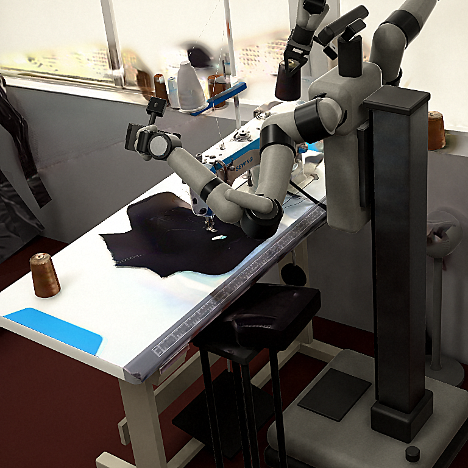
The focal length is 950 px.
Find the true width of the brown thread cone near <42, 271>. 0.06 meters
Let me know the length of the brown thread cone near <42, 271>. 0.12 meters
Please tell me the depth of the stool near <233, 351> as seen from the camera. 2.43 meters
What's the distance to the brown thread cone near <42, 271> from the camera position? 2.42 meters
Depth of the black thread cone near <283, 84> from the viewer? 2.64 meters
